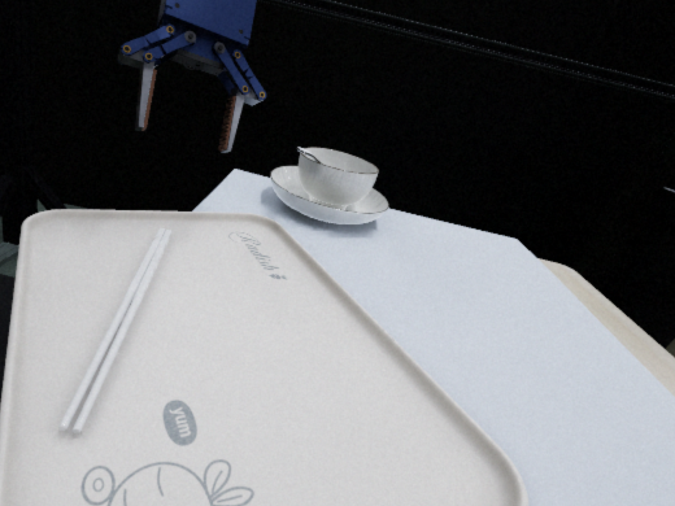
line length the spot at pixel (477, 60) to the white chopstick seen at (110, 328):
159.8 centimeters
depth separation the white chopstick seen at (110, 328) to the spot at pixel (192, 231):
17.3 centimeters
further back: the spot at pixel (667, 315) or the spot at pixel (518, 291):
The spot at pixel (667, 315)
